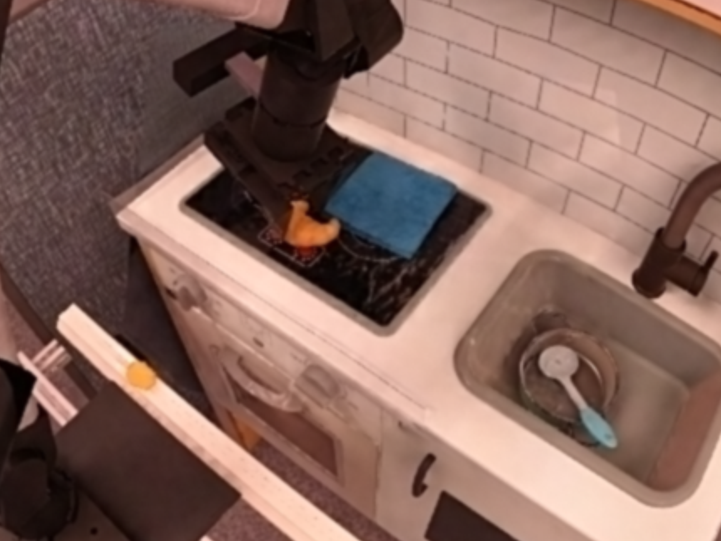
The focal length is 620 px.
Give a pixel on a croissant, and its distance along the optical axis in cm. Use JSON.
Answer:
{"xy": [299, 230], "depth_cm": 58.2}

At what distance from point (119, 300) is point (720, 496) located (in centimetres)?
76.5

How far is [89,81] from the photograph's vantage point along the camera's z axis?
61.4cm

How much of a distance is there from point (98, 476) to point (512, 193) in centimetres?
48.8

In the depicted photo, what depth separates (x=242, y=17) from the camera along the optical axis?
327 mm

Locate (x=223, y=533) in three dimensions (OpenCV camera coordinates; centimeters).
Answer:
(-23.8, 47.7, 103.2)

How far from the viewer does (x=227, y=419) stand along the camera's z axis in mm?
1038

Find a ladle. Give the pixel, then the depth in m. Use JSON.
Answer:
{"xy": [559, 357], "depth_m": 0.588}

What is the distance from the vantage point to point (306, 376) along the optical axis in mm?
571

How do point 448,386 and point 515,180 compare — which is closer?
point 448,386

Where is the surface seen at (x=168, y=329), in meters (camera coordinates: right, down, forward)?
(-0.306, 0.094, 0.956)

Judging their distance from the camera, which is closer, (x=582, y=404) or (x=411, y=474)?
(x=582, y=404)

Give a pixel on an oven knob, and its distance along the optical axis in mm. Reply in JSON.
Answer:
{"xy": [314, 379], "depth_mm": 564}

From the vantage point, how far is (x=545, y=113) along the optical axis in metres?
0.55

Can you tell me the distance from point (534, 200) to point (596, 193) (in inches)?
3.03

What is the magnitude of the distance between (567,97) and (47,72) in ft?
1.68

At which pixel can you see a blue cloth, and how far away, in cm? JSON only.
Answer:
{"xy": [403, 210], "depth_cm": 61.6}

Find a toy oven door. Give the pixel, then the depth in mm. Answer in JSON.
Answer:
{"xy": [322, 449], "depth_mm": 761}

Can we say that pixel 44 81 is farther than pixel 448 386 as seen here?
Yes

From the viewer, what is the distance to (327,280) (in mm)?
574

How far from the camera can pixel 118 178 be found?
72.0 cm

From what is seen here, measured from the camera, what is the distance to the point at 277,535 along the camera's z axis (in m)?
1.03
